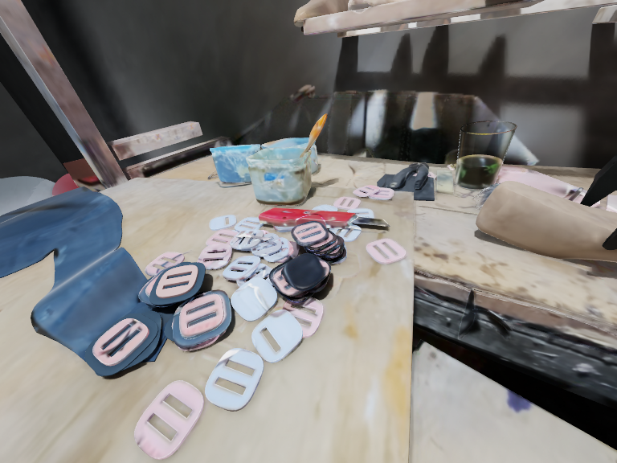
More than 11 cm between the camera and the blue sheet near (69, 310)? Yes.
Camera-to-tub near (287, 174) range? Close to 38.2 cm.
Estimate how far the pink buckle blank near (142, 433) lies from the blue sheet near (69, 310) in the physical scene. I'd say 15.3 cm.
